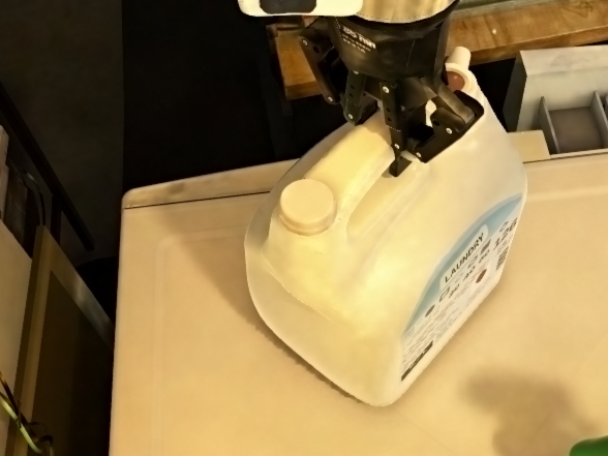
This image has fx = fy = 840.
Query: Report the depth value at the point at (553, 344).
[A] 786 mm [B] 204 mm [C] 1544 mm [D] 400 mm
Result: A
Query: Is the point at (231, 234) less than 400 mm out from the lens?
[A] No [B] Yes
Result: A
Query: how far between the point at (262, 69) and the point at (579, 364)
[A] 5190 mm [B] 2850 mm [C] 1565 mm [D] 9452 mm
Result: C
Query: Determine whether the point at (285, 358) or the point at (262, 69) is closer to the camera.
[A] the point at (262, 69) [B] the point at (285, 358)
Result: B
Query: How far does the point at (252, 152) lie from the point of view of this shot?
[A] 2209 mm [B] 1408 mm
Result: A
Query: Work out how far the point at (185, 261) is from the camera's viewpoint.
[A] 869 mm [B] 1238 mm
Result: A
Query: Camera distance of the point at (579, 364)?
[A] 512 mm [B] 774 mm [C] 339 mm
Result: B
